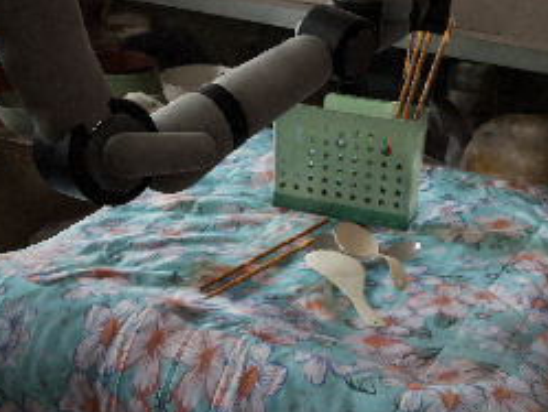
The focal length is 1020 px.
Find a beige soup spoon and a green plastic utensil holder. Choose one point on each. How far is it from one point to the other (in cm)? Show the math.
Beige soup spoon: pixel (353, 243), depth ≈ 124.2 cm
Green plastic utensil holder: pixel (366, 164), depth ≈ 128.0 cm
Offset in the image plane ≈ 10.2 cm
Depth offset = 128.0 - 124.2 = 3.8 cm
Distance = sqrt(offset in the image plane^2 + depth offset^2) = sqrt(10.2^2 + 3.8^2) = 10.9 cm
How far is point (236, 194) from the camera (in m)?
1.372
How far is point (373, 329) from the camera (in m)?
1.076
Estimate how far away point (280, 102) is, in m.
0.928
